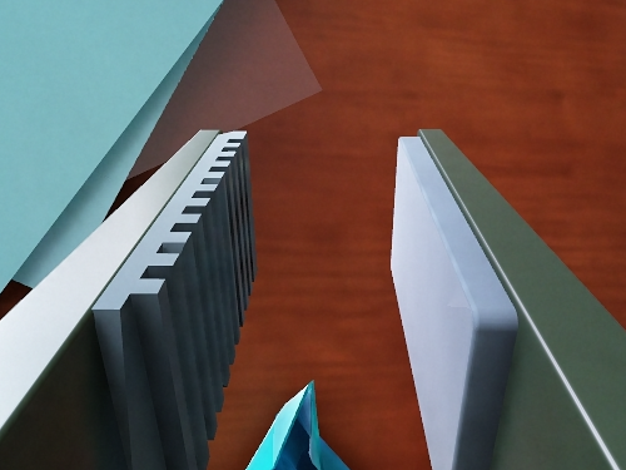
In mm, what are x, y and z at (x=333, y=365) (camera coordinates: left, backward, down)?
(-6, -159, 41)

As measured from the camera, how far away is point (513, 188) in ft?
0.586

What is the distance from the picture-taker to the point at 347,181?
16.8cm

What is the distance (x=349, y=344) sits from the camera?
0.527 ft

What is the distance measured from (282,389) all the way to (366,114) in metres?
0.093

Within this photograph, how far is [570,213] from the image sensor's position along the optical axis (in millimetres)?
181

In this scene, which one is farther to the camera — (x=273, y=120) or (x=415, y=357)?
(x=273, y=120)

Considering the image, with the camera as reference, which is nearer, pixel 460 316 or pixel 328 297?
pixel 460 316

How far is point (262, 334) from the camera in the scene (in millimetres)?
156

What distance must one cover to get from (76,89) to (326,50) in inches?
3.13

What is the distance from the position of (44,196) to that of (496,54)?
157 millimetres

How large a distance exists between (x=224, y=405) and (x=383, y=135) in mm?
100

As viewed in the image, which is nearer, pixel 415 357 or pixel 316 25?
pixel 415 357

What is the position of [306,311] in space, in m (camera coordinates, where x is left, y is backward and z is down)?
(0.002, -0.159, 0.024)

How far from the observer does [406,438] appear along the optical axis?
0.524ft

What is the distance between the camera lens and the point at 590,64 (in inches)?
7.54

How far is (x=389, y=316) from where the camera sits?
16.4cm
